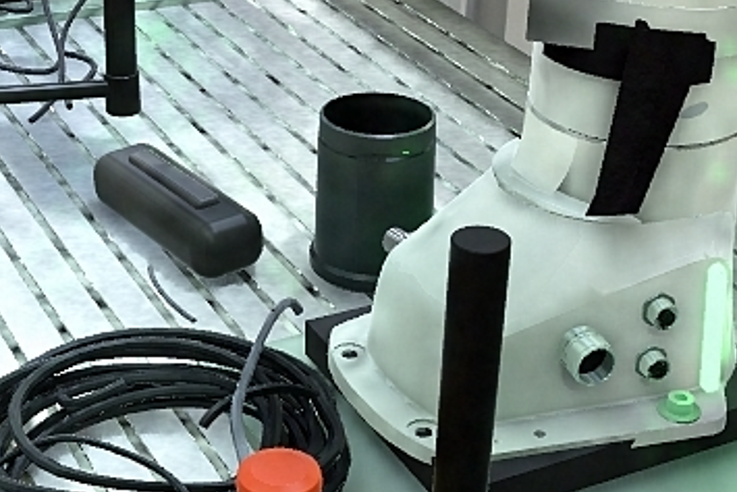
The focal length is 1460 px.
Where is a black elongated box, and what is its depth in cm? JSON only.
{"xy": [175, 206], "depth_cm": 91.9}
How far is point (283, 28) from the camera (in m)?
1.300
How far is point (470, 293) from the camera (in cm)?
56.7
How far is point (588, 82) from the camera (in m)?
0.676
